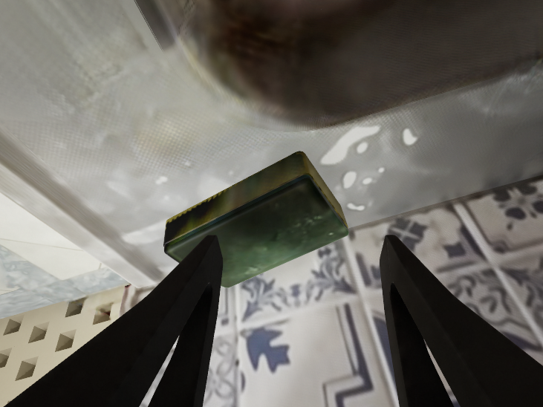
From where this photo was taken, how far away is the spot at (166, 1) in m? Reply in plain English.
Looks like 0.154 m.
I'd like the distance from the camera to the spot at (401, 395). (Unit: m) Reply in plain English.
Close to 0.090 m.
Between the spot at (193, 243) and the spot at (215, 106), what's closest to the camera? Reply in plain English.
The closer one is the spot at (215, 106).
